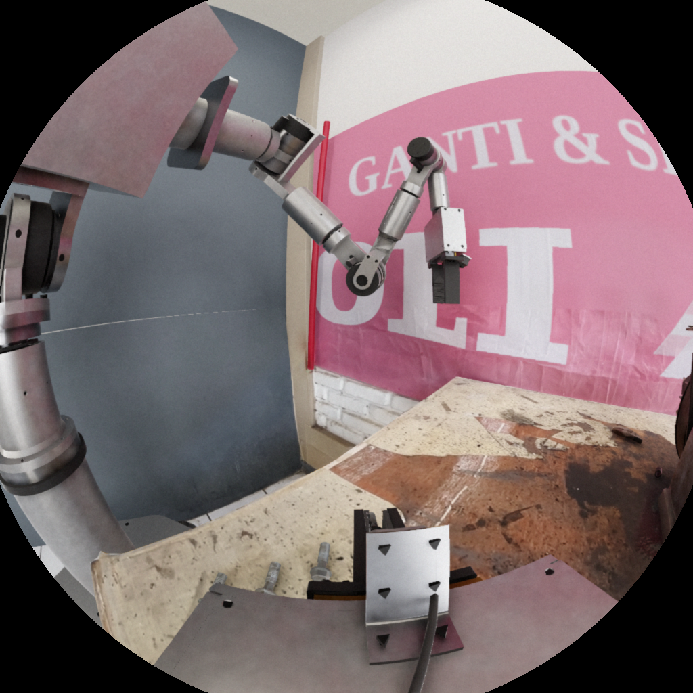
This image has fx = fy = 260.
<question>Does the camera see the surface at column 566, row 488 at a greater distance than the cover bolt at column 315, row 573? (yes/no)</question>
<answer>Yes.</answer>
<question>Does the camera see the surface at column 157, row 384 at a greater distance than the surface at column 289, row 366? (yes/no)</question>
<answer>No.</answer>
<question>Does the camera see the surface at column 242, row 517 at a greater distance than the surface at column 119, row 394? (yes/no)</question>
<answer>No.</answer>
<question>Does the camera see the surface at column 160, row 534 at a greater distance than the surface at column 222, row 440? (yes/no)</question>
<answer>No.</answer>
<question>Tell me how far it is between the cover bolt at column 315, row 573 and the surface at column 160, row 534. Use cm. Just the number.</question>
<answer>60.8</answer>
<question>How much is the distance from the surface at column 242, row 517 to the surface at column 157, row 384 in cm? Just the number.</question>
<answer>75.3</answer>
<question>Report the point-to-point distance between the surface at column 119, row 394 and the surface at column 222, row 440. Use cm. Just the number.</question>
<answer>44.6</answer>
